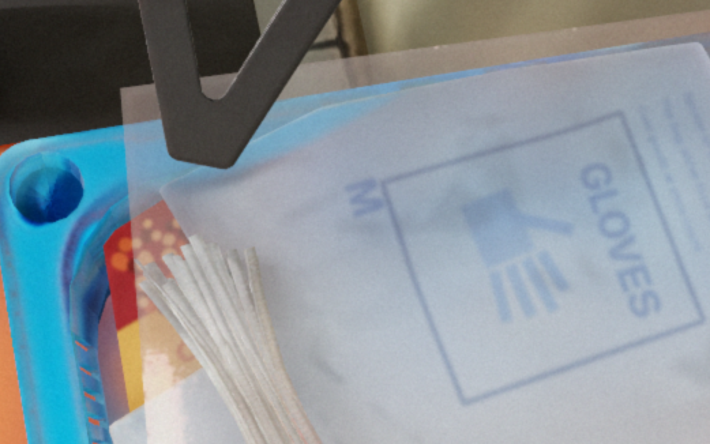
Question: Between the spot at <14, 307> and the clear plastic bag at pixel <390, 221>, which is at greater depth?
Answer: The spot at <14, 307>

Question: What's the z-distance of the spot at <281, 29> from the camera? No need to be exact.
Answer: Around 0.27 m

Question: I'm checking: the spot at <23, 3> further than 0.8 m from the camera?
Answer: Yes

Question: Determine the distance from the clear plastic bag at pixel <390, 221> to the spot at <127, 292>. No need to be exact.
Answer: Around 0.12 m

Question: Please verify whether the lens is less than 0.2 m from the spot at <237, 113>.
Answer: No

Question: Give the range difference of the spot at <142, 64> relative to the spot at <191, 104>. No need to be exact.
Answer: Around 0.73 m

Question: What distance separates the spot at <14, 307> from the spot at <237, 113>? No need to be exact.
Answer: Around 0.12 m

